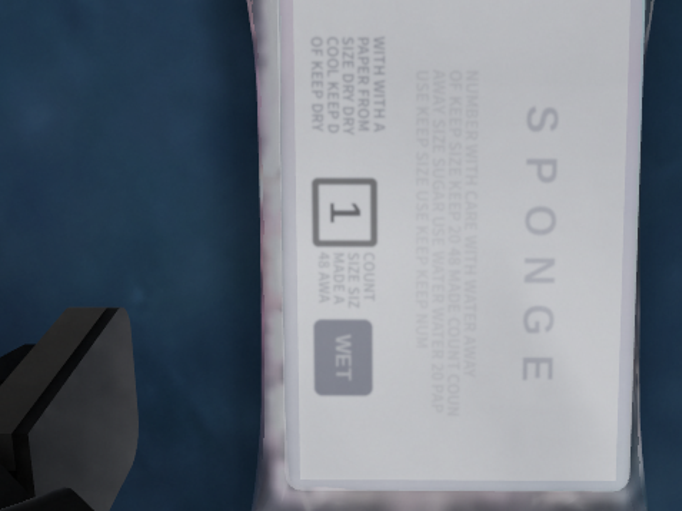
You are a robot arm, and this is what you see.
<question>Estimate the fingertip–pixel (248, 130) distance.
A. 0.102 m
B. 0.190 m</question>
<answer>A.</answer>
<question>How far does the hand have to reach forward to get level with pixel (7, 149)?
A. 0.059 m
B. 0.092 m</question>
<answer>B.</answer>
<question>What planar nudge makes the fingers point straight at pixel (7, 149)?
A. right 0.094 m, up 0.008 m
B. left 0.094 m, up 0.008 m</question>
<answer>B.</answer>
